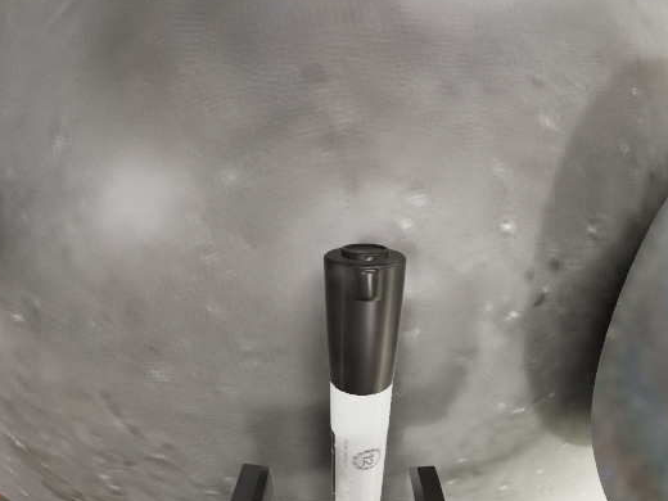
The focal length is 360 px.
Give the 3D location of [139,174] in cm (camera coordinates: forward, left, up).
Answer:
(8.0, 4.9, 1.9)

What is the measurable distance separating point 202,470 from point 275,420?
3.8 cm

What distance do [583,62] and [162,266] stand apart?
0.137m

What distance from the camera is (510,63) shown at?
8.0 cm

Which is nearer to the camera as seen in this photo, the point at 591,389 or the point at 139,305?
the point at 139,305

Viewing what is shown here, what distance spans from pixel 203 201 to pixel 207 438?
74 millimetres

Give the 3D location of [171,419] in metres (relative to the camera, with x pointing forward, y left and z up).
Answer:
(0.096, 0.051, -0.053)

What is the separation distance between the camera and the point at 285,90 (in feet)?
0.257

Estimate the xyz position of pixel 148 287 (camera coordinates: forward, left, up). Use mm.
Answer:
(86, 50, -10)

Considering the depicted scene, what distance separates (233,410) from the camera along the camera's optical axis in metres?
0.096

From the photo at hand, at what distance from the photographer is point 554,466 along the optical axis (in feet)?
0.386

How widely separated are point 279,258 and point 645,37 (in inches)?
6.03

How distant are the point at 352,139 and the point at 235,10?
0.148 feet

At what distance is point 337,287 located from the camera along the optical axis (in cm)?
7.4

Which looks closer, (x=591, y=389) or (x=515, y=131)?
(x=515, y=131)

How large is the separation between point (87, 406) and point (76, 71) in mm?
104

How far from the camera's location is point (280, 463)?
0.335ft

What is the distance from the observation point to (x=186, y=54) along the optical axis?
0.243 ft

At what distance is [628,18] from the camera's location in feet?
0.254

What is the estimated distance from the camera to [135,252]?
0.275 ft
